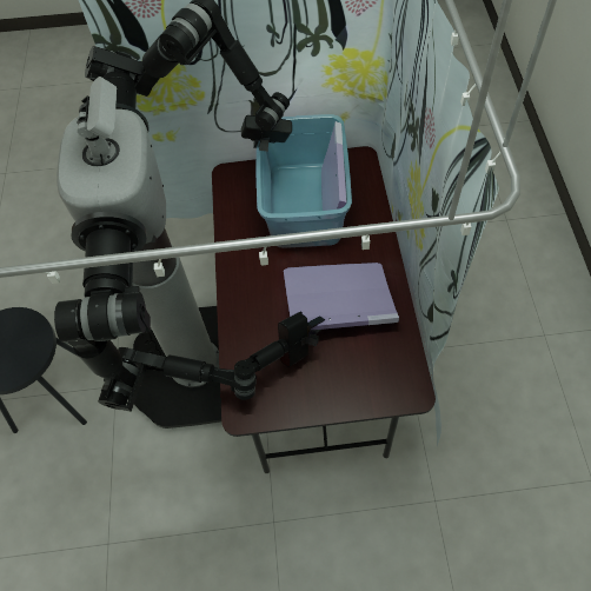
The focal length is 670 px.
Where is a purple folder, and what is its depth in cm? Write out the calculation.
Pixel: (358, 293)
Opposite edges: (287, 299), (389, 292)
Span in the image = sqrt((389 - 287)^2 + (299 - 292)^2) = 102 px
Actual span ≈ 31.8 cm
Distance = focal length * actual span / span in the image = 670 * 31.8 / 102 = 208.9 cm
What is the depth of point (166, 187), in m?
2.51
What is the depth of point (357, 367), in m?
1.98
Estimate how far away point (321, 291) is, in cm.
206.5
